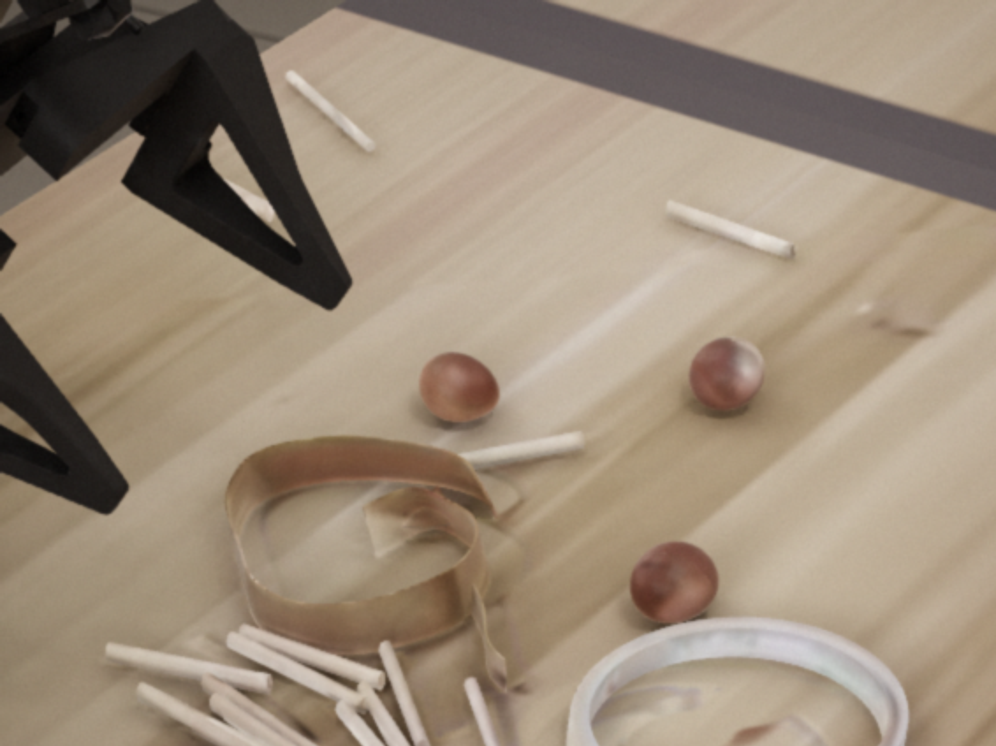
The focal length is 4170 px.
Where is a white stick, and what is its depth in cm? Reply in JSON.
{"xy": [509, 454], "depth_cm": 125.6}
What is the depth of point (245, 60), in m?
1.16
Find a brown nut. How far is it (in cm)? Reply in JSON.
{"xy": [688, 593], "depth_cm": 117.5}
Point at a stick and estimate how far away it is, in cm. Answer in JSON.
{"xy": [273, 660], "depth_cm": 116.4}
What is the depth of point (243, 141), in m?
1.16
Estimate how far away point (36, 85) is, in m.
1.12
